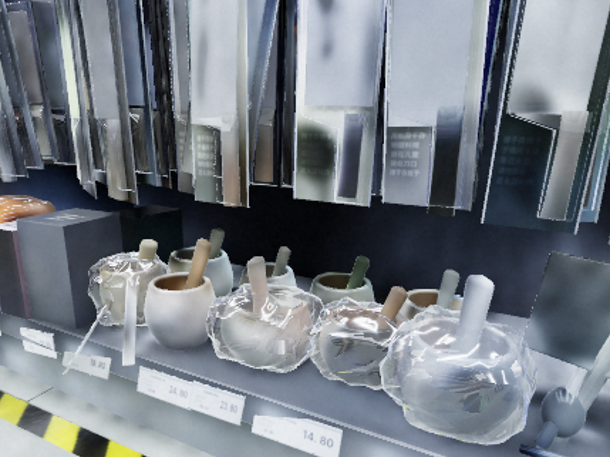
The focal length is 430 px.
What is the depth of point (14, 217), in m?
0.80
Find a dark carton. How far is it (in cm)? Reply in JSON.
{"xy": [64, 288], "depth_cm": 72.6}
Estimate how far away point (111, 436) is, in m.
0.71
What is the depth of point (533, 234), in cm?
79.5
